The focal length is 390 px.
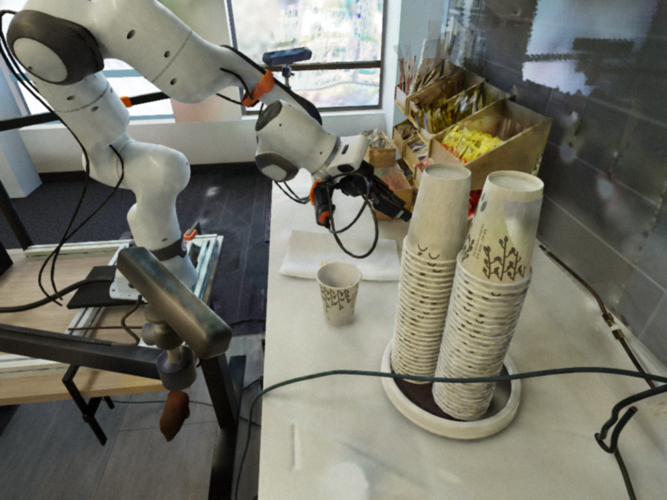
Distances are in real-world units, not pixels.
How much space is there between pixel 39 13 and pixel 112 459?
1.50 meters

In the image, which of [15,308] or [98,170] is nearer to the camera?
[98,170]

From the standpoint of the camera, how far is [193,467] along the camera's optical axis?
1434mm

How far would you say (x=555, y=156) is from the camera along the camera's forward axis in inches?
31.41

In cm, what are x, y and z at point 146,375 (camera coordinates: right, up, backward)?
(-21.6, -14.5, -45.8)

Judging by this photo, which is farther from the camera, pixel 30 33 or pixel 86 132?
pixel 86 132

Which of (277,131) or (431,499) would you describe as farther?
(277,131)

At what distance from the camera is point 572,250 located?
76.7 centimetres

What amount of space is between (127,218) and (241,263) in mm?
1555

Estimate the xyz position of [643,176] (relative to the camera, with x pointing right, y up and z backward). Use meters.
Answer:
(0.470, 0.111, -0.598)

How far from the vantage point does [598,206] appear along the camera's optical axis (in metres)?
0.69

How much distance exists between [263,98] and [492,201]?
0.54 metres

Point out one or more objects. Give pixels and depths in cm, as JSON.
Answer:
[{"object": "round tray", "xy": [426, 409], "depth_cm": 62.3}, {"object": "yellow condiment packets", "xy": [439, 122], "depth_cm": 86.2}, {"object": "cable", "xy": [468, 379], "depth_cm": 51.1}]

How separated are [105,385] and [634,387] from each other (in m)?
1.00

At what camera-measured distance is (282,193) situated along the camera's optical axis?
1334 mm

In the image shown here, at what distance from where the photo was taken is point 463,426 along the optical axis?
0.59 metres

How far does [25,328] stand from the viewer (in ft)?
1.62

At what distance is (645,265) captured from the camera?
0.61 metres
